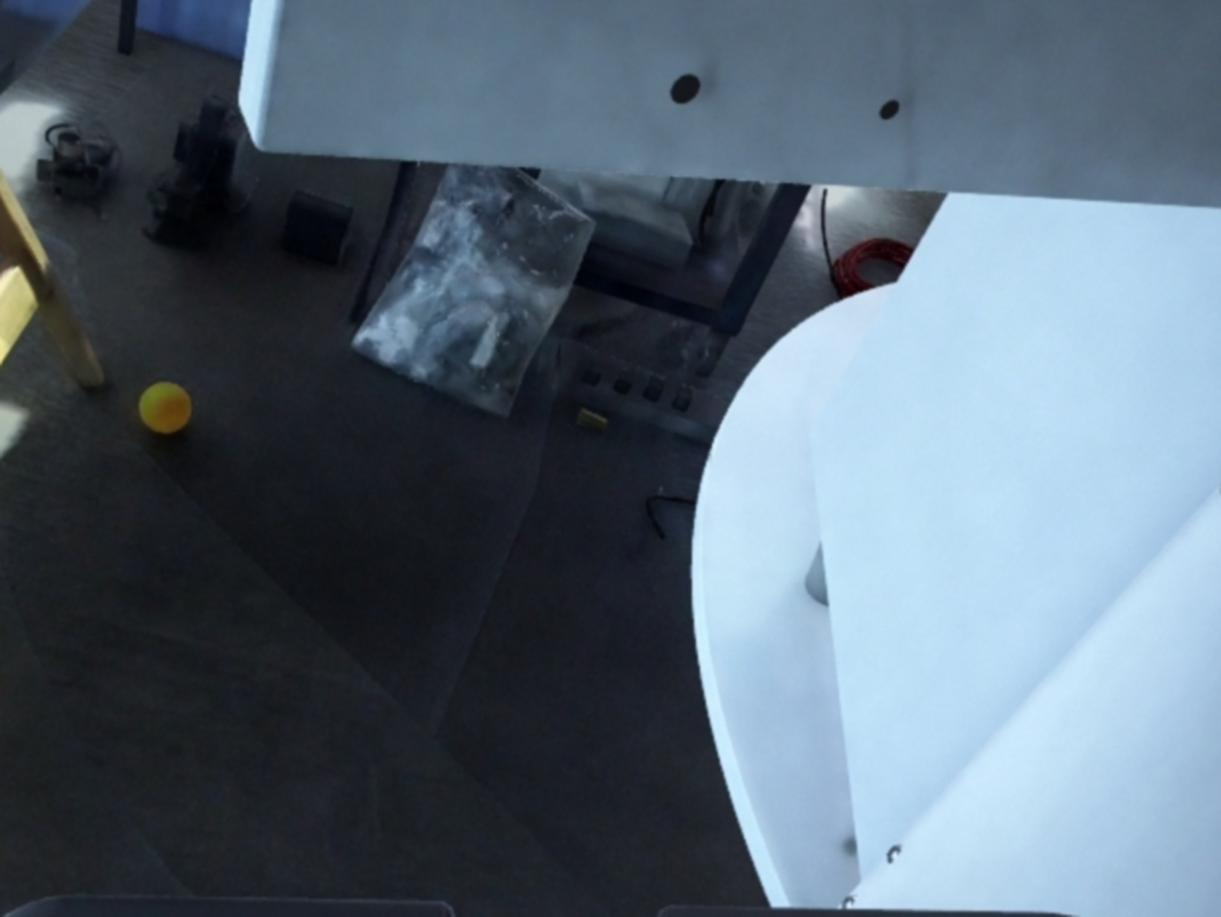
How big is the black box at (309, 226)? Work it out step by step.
Physical size ≈ 10.3 cm
Opposite edges: (284, 218), (345, 238)
Size in the image = √((345 − 284)² + (238 − 218)²) = 64 px
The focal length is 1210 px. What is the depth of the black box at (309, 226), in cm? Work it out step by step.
Distance = focal length × physical size / size in the image = 1210 × 10.3 / 64 = 194.7 cm
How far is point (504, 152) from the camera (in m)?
0.139
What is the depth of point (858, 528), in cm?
52.7
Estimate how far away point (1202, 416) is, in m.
0.319
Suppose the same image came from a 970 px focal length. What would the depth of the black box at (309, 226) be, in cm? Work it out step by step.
Distance = focal length × physical size / size in the image = 970 × 10.3 / 64 = 156.1 cm
